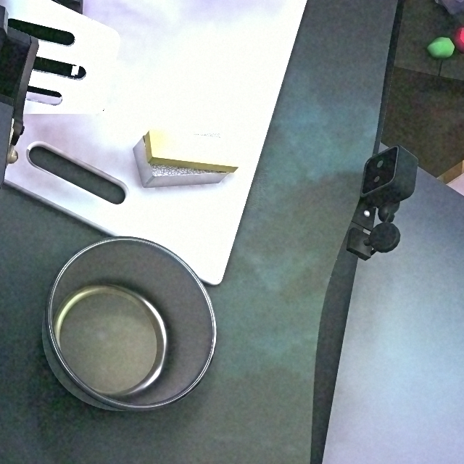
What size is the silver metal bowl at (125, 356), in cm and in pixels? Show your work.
True span ≈ 12.1 cm
Edge pixels: (129, 236), (129, 411)
Span in the image = 411 - 236 = 175 px
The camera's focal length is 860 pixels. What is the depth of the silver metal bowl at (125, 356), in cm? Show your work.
Distance = focal length × true span / span in the image = 860 × 12.1 / 175 = 59.5 cm
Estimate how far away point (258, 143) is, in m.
0.747
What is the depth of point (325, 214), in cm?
76.2
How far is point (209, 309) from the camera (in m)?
0.603
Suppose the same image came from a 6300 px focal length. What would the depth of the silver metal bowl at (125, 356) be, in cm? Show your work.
Distance = focal length × true span / span in the image = 6300 × 12.1 / 175 = 435.6 cm
